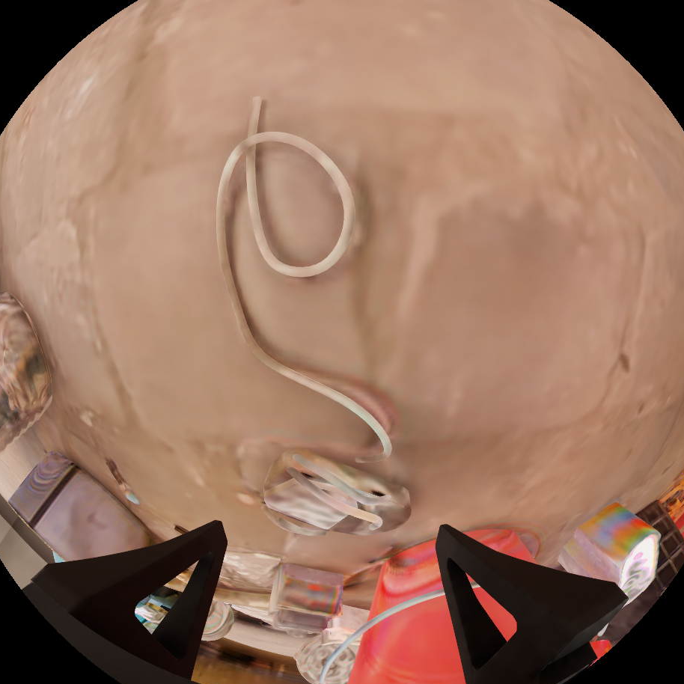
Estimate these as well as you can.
[request] Find the distance between the pot located at (96, 526) and the camera. In inches, please. Tell me briefly.
[reply] Somewhere near 5.2 inches.
[request] What is the distance between the camera and the spot at (516, 550) (inches)? Tell me briefly.
[reply] Close to 4.7 inches.
[request] Could you check which is nearer to the camera, the grey electrical box located at (290, 607) or the spot at (209, 525)? Answer in a sentence.
[reply] It's the spot at (209, 525).
[request] Depth to the spot at (115, 543), please. In inches, please. Answer in a sentence.
[reply] It's roughly 5.5 inches from the lens.
[request] Which lies at a shorter distance from the camera: the spot at (222, 634) or the spot at (349, 479)? Answer in a sentence.
[reply] It looks like the spot at (349, 479) is nearer.
[request] I need the actual distance from the pot located at (96, 526) to the spot at (426, 647), not the on-screen one. In inches, please. Tell me briefly.
[reply] Looks like 10.2 inches.
[request] How far does the camera sit from the spot at (426, 647) (inches)? Tell me briefly.
[reply] 2.8 inches.
[request] What depth would a depth sensor at the camera report for the spot at (281, 620) (inches)? Tell me briefly.
[reply] Somewhere near 5.0 inches.
